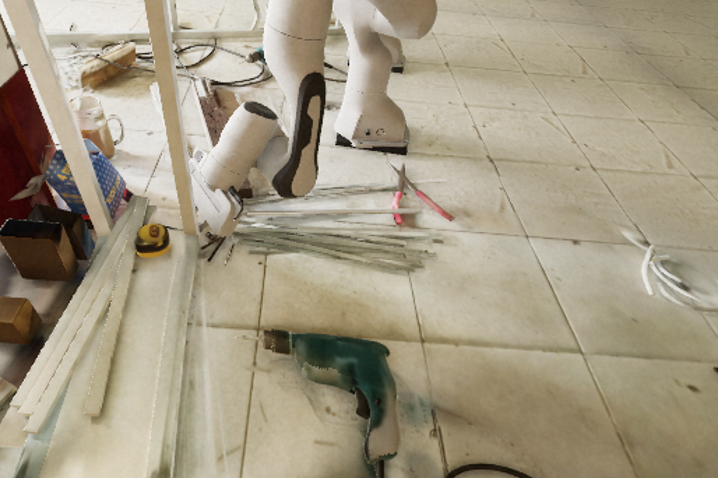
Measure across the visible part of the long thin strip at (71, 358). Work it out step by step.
Real size ~ 27.8 cm
Endpoints: (30, 433), (117, 277)
Size in pixels = sqrt((117 - 30)**2 + (433 - 277)**2) = 179 px
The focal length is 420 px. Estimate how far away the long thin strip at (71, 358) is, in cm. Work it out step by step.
Depth = focal length * real size / size in pixels = 420 * 27.8 / 179 = 65.2 cm
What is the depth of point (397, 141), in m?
1.206
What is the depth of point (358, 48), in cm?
104.1
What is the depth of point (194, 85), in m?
1.310
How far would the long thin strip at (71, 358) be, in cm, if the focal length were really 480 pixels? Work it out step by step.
Depth = focal length * real size / size in pixels = 480 * 27.8 / 179 = 74.5 cm
